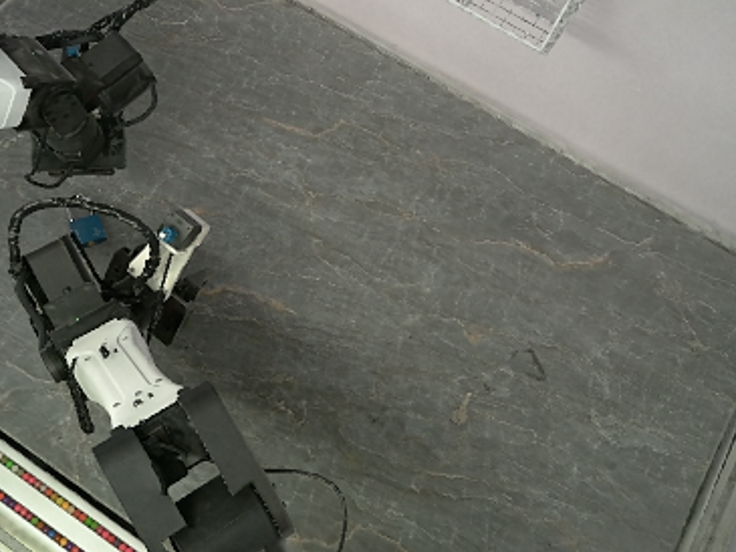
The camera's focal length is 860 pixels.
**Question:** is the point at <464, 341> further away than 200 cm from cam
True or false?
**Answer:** false

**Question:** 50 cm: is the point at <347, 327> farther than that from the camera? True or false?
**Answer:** true

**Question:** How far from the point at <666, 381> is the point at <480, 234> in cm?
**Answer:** Looks like 29.0 cm.

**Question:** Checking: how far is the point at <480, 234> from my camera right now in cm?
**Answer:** Roughly 112.3 cm from the viewpoint.

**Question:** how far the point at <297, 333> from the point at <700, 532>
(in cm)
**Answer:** Estimated: 52.9 cm.

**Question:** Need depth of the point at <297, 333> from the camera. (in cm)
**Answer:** It's 103.6 cm away.

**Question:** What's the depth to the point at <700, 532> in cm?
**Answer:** 103.4 cm.

